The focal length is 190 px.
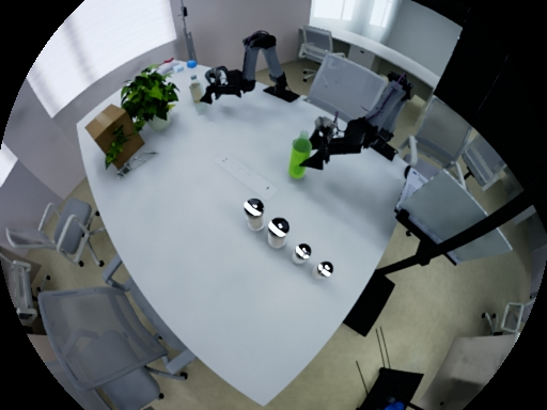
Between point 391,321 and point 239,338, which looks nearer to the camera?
point 239,338

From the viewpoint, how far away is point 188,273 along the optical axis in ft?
1.799

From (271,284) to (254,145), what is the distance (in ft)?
1.852

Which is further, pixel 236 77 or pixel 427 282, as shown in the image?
pixel 427 282

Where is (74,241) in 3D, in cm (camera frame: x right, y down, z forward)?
(-153.0, 28.3, 88.3)

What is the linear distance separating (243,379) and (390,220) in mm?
760

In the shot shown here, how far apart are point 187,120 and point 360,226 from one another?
3.207 feet

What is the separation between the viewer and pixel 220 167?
0.745 meters

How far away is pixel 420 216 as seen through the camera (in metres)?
0.490

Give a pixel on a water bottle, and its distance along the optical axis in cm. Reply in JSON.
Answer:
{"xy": [194, 89], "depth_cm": 78.4}

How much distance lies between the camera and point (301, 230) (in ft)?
2.073

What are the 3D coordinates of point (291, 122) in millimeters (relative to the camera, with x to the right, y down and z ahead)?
(87, -409, 888)

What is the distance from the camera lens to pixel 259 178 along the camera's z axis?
72.0 centimetres

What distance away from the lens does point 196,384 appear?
0.844 meters

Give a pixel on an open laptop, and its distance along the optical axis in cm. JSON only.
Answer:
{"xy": [442, 219], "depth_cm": 41.3}

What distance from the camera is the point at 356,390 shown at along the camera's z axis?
83.6 centimetres

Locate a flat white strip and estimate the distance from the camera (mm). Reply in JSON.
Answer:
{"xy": [224, 162], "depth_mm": 754}

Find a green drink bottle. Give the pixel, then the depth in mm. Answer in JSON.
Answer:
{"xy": [299, 144], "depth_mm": 557}

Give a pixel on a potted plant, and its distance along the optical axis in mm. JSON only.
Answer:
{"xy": [155, 92], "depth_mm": 639}

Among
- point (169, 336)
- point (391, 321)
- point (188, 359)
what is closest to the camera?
point (188, 359)

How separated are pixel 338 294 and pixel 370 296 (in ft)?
2.750

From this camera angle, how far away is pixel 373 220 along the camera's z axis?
654 millimetres

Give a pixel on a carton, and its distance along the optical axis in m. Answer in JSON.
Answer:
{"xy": [105, 130], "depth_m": 0.567}
